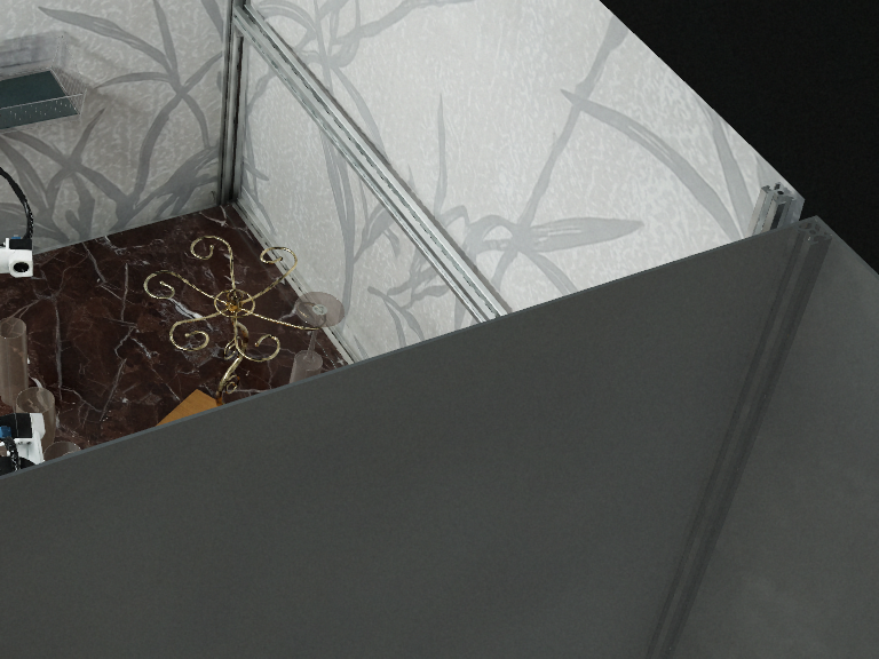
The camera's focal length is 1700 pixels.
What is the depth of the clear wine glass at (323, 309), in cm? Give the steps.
Real size ~ 7.0 cm
Opposite edges: (295, 309), (344, 309)
Apparent size = 344 - 295 = 49 px
Distance from the camera = focal length * real size / apparent size = 1700 * 7.0 / 49 = 242.9 cm
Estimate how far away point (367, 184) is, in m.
2.543
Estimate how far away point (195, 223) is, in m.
2.992
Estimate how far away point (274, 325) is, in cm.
283.5
